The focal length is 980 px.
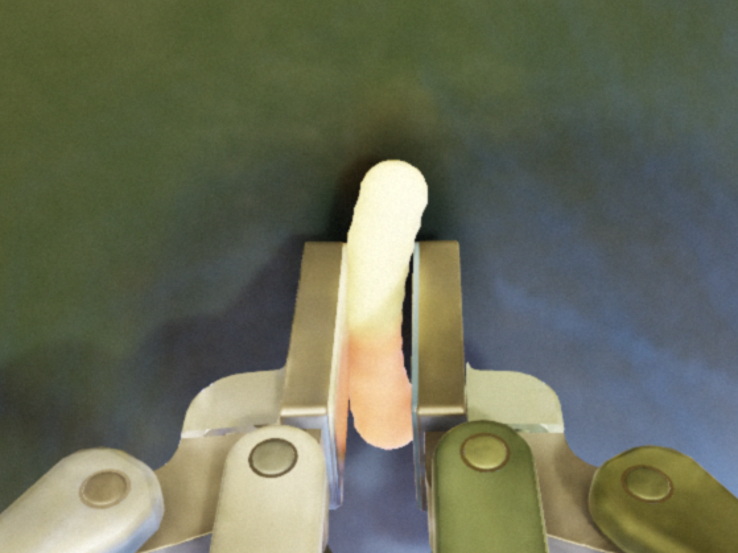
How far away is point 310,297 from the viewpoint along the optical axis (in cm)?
13.8

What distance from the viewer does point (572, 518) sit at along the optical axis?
0.372 ft

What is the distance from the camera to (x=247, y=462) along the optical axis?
114 mm

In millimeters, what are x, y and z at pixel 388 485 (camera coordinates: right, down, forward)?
(4, 42, 201)

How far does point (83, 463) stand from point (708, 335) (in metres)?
0.11

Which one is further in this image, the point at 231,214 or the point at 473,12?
the point at 231,214

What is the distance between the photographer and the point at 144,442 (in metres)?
0.19

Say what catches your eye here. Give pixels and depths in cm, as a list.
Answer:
- gummy worm (369,279): 14.6 cm

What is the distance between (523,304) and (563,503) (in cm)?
5.8

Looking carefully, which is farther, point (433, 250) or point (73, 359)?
point (73, 359)

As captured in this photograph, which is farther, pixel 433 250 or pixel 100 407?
pixel 100 407

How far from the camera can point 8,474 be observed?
0.20 m

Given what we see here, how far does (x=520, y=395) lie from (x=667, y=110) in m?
0.05

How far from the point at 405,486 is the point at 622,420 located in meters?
0.05

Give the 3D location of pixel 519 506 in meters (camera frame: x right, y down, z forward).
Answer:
(0.017, 0.025, 0.108)

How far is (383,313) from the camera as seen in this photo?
0.15 metres

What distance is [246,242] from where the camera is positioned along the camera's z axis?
159mm

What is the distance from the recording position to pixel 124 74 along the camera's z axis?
139 millimetres
